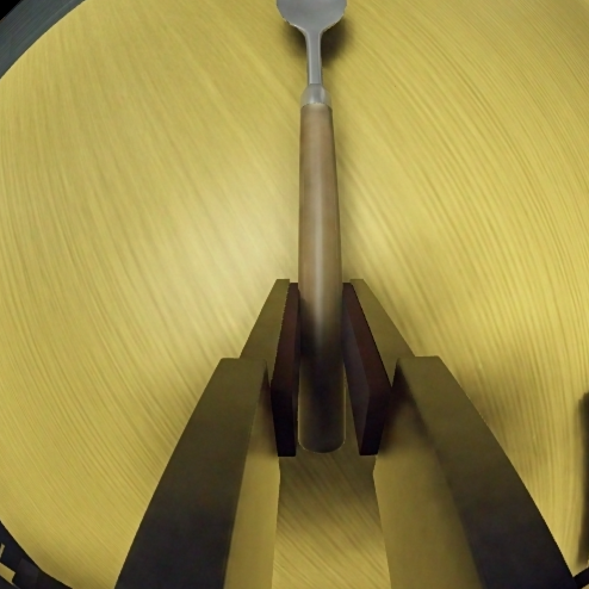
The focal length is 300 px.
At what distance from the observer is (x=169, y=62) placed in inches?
4.03

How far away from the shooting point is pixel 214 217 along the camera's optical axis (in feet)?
0.338

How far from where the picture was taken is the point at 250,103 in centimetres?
10.1

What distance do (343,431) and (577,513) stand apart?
22.4cm

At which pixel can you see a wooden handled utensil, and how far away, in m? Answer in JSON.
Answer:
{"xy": [317, 295], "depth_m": 0.071}

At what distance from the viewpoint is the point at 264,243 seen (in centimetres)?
10.3

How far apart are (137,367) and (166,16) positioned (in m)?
0.183

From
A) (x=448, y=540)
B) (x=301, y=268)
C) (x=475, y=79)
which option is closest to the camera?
(x=448, y=540)

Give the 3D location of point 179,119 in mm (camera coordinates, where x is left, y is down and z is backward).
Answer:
(48, -73, -103)

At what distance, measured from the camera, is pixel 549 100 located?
0.309ft

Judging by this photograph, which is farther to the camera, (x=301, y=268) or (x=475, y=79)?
(x=475, y=79)

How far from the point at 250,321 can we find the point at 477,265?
0.088m

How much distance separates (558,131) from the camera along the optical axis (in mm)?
95

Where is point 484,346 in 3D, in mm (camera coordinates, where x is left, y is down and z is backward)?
(-75, 19, -100)

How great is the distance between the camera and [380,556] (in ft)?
0.341

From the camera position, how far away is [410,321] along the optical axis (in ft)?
0.331

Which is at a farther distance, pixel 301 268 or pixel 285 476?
pixel 285 476

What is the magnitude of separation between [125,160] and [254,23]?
0.291ft
